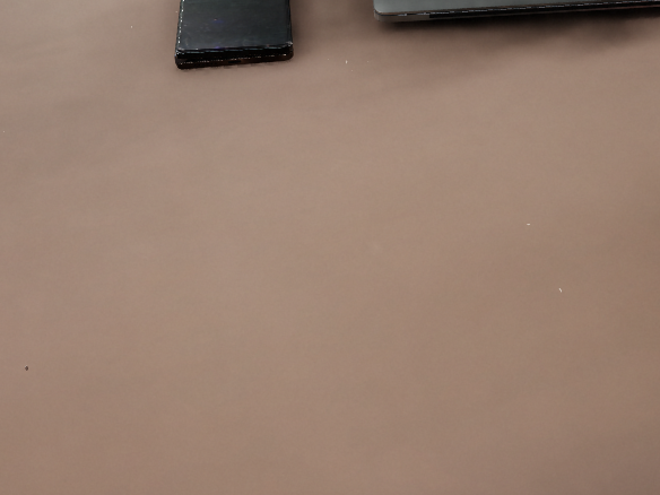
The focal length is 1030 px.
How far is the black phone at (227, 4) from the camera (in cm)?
65.5
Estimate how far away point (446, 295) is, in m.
0.439
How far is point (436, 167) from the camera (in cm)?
51.8
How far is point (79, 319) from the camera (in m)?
0.445
